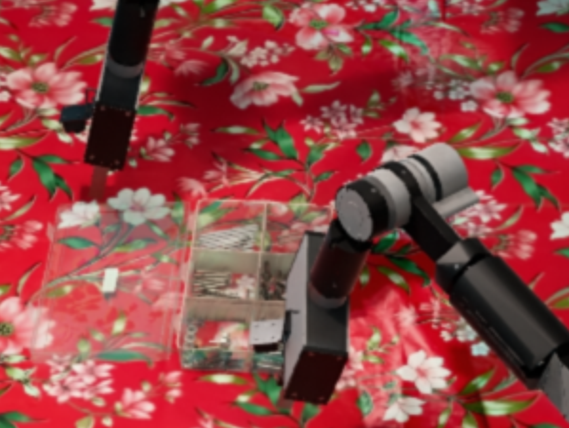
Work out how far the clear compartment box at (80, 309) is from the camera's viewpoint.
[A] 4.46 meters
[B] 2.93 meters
[B]
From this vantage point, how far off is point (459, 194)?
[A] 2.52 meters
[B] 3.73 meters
[A]
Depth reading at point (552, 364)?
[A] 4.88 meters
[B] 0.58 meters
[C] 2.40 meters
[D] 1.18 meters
[C]
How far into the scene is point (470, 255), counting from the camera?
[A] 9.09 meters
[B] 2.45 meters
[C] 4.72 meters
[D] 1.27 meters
[B]
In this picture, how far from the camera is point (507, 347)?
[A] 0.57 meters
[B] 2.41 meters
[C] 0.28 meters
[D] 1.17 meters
[B]
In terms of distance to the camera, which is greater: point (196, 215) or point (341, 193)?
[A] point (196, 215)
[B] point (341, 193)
[A]
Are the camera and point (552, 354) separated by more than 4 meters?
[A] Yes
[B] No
[B]
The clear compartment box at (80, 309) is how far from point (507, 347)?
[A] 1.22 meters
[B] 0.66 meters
[B]
